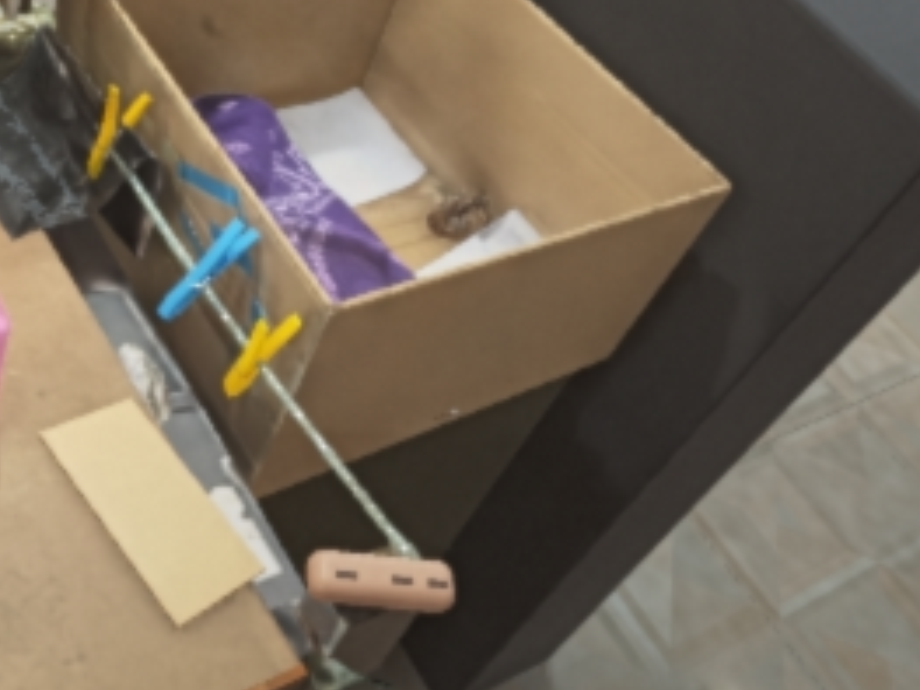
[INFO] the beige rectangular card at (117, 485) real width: 66 mm
